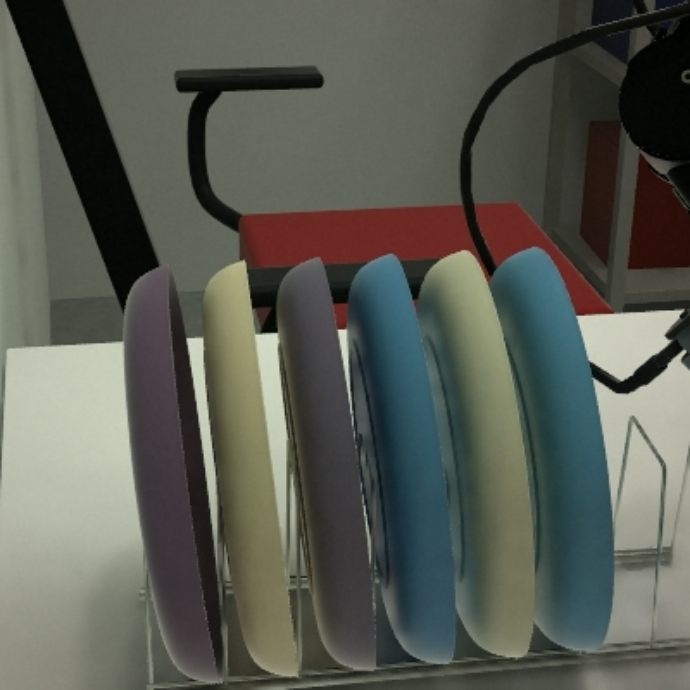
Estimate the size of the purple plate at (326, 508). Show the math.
Actual span ≈ 18.2 cm
Edge pixels: (298, 265), (351, 667)
Apparent span = √((351 - 298)² + (667 - 265)²) = 405 px
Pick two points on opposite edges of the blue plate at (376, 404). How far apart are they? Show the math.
Actual span ≈ 18.4 cm
Edge pixels: (370, 262), (431, 662)
Apparent span = √((431 - 370)² + (662 - 262)²) = 405 px
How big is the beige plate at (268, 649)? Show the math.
Actual span ≈ 17.9 cm
Edge pixels: (218, 272), (269, 672)
Apparent span = √((269 - 218)² + (672 - 272)²) = 403 px
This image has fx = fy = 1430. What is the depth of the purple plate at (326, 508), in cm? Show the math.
Distance from the camera = focal length · actual span / apparent span = 1430 · 18.2 / 405 = 64.3 cm
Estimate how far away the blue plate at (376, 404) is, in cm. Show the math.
Distance from the camera = focal length · actual span / apparent span = 1430 · 18.4 / 405 = 65.0 cm
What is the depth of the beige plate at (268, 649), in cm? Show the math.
Distance from the camera = focal length · actual span / apparent span = 1430 · 17.9 / 403 = 63.5 cm
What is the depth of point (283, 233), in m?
2.199
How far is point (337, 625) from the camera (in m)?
0.622
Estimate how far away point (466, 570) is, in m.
0.654
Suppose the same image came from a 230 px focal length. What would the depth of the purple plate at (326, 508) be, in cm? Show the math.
Distance from the camera = focal length · actual span / apparent span = 230 · 18.2 / 405 = 10.3 cm
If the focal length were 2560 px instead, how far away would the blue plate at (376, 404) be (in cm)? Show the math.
Distance from the camera = focal length · actual span / apparent span = 2560 · 18.4 / 405 = 116.3 cm
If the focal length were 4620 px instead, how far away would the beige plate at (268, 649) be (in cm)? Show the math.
Distance from the camera = focal length · actual span / apparent span = 4620 · 17.9 / 403 = 205.2 cm
